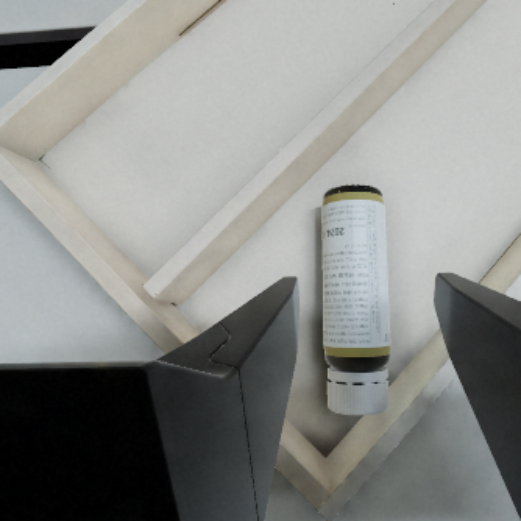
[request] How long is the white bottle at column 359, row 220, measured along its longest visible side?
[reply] 6.3 cm
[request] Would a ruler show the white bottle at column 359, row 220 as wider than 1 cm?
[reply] Yes
